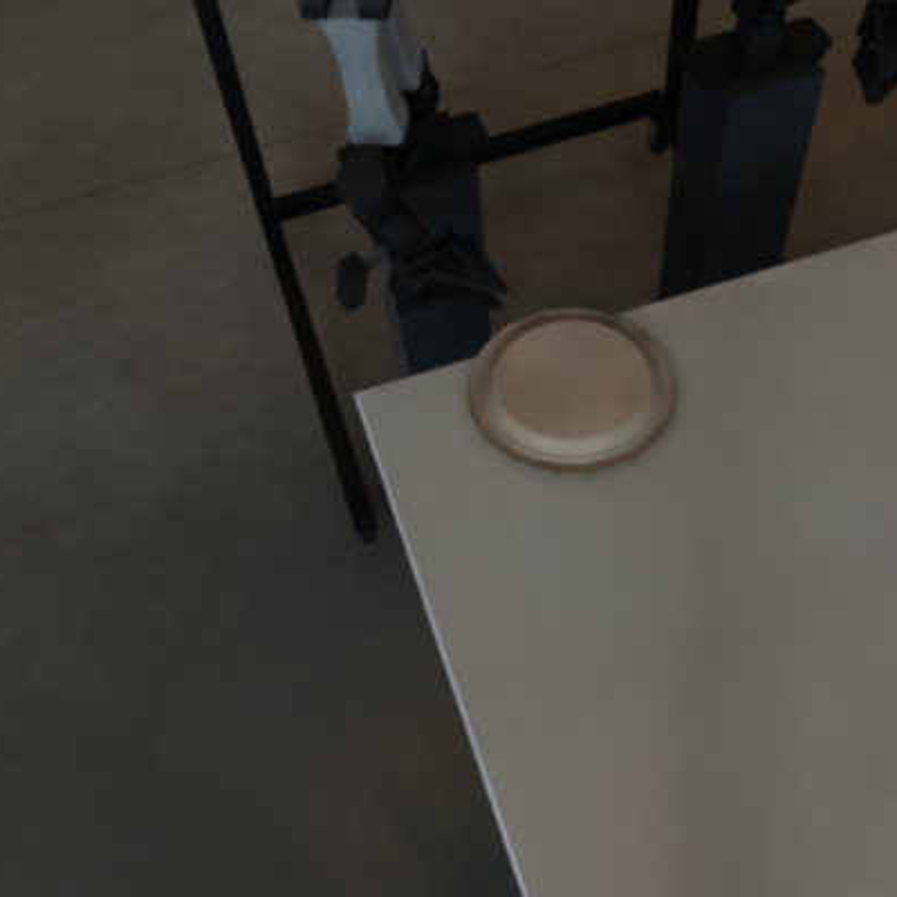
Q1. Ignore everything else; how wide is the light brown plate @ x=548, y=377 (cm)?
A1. 23.0 centimeters

